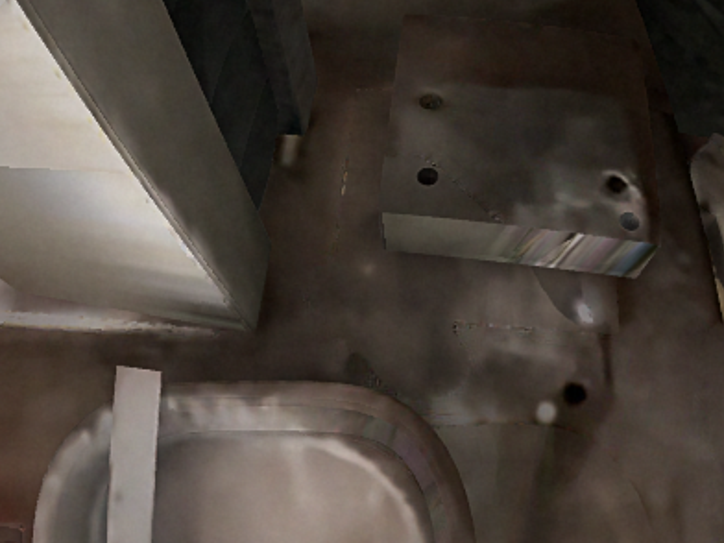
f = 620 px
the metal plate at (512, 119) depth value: 25 cm
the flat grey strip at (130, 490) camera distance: 18 cm
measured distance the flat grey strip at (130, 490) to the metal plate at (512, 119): 20 cm
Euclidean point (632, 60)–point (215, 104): 19 cm
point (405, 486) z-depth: 20 cm
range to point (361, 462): 21 cm
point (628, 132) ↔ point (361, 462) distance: 18 cm
